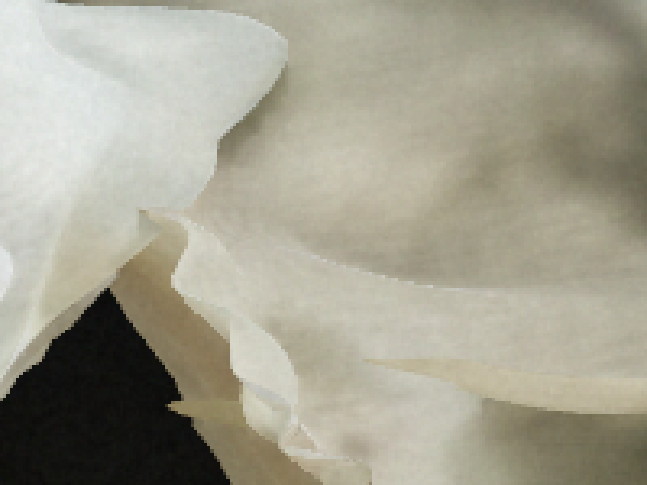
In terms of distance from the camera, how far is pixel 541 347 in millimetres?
453

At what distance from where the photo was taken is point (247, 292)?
1.506 ft

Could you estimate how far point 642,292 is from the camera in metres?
0.45

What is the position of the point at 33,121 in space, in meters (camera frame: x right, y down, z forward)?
(-0.021, -0.009, 0.460)

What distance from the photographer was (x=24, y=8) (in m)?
0.47

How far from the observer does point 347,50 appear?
1.536 feet

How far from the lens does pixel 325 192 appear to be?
0.47 metres

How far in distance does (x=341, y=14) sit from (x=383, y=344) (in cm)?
2.7

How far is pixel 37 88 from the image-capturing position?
0.46 meters

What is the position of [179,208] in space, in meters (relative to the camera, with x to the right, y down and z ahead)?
(-0.010, -0.002, 0.464)

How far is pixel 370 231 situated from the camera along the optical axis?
1.533ft

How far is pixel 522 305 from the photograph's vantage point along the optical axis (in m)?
0.46

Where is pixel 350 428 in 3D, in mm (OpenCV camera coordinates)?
(2, 13, 459)
